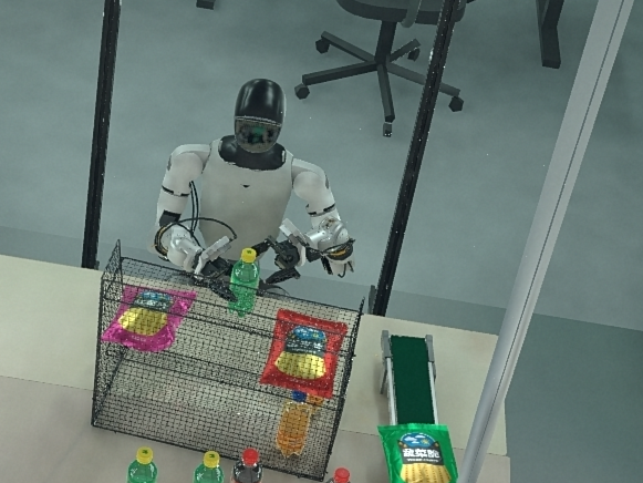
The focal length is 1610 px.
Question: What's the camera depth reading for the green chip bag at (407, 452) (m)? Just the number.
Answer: 3.28

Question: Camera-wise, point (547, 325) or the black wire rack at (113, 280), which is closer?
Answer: black wire rack at (113, 280)

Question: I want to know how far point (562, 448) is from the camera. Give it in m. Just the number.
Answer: 4.67

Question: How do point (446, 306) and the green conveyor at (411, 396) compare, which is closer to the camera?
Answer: green conveyor at (411, 396)

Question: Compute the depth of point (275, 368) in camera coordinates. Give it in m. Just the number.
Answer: 3.22

